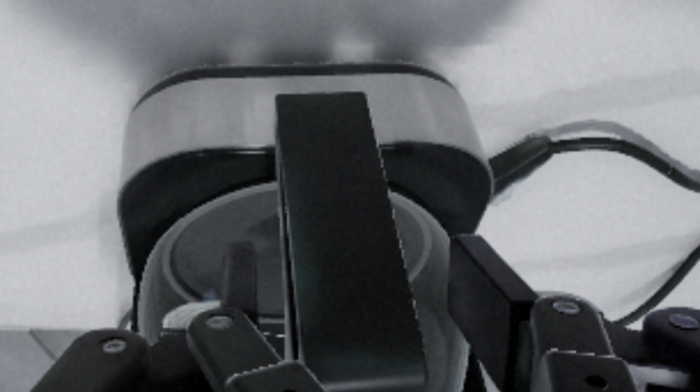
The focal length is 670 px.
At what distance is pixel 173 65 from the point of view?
243 mm

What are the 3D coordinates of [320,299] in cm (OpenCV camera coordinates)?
(-0.7, 2.2, 14.6)

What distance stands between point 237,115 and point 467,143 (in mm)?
81

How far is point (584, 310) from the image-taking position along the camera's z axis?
0.13m

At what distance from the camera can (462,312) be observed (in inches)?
6.54

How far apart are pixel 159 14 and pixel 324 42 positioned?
2.42 inches

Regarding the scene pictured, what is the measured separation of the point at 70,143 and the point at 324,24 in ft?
0.39

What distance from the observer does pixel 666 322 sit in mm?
128

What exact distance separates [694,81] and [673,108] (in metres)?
0.02

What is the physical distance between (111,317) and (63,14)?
0.754ft

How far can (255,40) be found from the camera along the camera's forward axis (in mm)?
239

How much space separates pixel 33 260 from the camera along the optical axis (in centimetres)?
33.5

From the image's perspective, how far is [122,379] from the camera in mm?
105

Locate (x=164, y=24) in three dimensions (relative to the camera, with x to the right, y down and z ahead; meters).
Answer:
(-0.066, -0.061, 0.226)

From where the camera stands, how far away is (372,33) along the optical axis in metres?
0.24

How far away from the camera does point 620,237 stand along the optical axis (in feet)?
1.29

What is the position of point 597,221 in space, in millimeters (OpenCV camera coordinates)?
(129, 12, 377)

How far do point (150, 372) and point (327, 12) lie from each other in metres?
0.16
